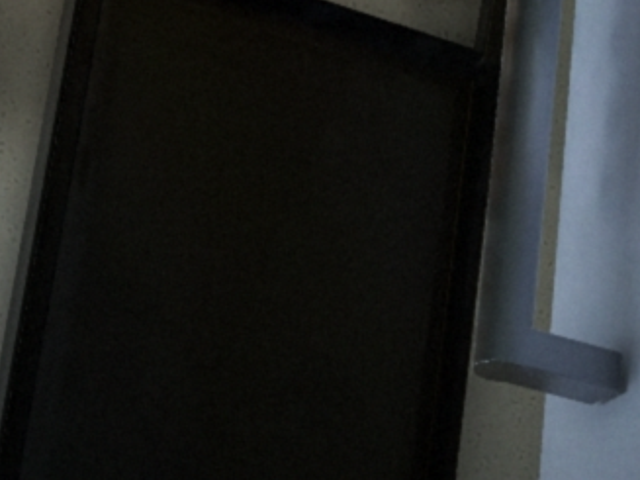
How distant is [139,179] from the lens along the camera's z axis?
133.4 centimetres

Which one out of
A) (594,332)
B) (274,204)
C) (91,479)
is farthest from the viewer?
(274,204)

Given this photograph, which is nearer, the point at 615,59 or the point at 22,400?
the point at 615,59

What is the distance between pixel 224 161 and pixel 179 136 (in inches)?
0.96

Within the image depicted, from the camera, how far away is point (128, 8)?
136.0cm

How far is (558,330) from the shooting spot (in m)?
0.807

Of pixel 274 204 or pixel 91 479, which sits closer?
pixel 91 479

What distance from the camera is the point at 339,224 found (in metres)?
1.372

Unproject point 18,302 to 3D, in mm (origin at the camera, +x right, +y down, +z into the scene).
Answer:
(-132, 27, 1281)

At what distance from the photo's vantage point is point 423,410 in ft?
4.464

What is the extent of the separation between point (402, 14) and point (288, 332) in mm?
191

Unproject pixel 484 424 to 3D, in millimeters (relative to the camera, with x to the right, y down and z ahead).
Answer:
(78, 87, 1387)

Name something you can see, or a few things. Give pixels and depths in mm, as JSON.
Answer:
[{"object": "black tray", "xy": [186, 114], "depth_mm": 1355}]

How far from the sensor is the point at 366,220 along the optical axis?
1.379 m

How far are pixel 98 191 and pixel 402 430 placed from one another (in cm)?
17.8

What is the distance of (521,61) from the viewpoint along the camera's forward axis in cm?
78.4

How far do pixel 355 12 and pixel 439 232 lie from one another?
0.112 meters

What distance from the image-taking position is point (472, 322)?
1366 millimetres
